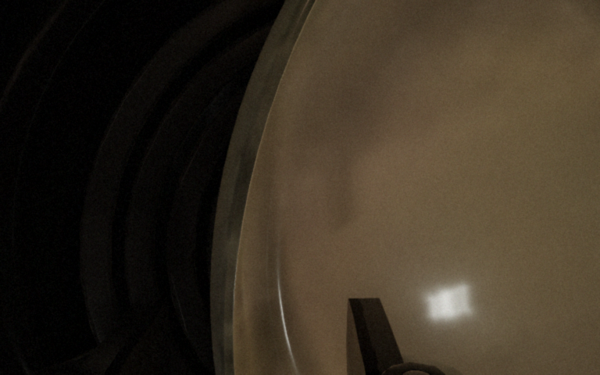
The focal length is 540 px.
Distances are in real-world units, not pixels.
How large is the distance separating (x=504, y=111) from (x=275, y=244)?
90mm

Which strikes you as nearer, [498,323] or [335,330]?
[335,330]

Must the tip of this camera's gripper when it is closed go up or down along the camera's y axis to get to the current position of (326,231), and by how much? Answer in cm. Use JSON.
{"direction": "up", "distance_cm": 2.2}

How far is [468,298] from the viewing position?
189 millimetres

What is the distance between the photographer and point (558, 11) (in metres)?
0.182

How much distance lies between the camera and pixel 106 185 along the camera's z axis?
144mm

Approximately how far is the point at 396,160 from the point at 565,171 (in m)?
0.071

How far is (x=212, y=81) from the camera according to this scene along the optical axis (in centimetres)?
15.0

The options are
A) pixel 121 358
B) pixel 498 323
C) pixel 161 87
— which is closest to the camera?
pixel 121 358

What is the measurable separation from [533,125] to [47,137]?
0.156 m

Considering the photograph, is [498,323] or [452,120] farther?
[498,323]

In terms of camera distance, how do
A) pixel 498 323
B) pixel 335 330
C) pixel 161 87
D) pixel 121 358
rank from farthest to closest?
pixel 498 323 > pixel 335 330 > pixel 161 87 > pixel 121 358

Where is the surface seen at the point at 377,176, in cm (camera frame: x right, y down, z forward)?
(2.4, -0.4, 16.8)

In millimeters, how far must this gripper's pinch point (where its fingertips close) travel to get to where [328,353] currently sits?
48

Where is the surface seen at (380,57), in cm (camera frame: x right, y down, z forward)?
(2.4, -3.9, 16.1)

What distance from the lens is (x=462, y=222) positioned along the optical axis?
0.183 m

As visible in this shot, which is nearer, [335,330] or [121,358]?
[121,358]

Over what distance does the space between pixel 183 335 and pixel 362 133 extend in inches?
3.94

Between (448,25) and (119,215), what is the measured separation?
0.123 meters

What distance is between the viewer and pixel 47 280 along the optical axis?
0.158 meters

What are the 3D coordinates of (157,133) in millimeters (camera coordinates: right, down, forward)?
(-39, -15, 147)

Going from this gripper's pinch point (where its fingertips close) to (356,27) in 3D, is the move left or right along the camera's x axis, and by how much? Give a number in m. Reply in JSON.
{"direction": "right", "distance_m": 0.027}

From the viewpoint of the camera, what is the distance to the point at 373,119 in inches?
6.46

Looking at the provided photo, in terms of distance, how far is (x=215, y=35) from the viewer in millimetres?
148

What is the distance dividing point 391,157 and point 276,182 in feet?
0.126

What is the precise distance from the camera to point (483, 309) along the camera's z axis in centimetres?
19.3

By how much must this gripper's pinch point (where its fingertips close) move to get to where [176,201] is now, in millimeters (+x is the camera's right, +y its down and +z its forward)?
(-25, -32, 20)
